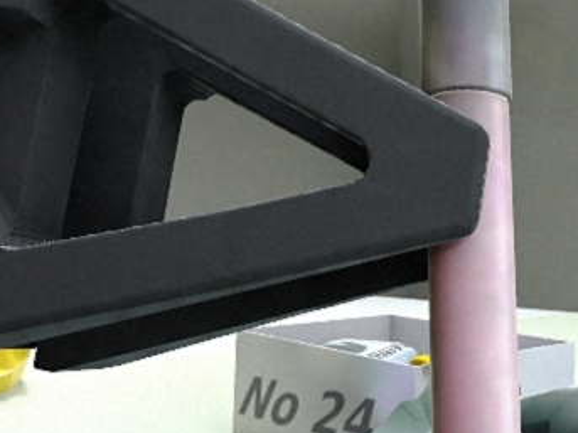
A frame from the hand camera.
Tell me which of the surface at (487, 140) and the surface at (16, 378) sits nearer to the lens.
the surface at (487, 140)
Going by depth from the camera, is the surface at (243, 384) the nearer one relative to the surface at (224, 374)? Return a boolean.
true
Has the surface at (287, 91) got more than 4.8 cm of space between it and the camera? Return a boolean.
true
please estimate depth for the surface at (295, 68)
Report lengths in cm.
12.1 cm
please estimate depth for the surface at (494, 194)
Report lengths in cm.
12.0 cm
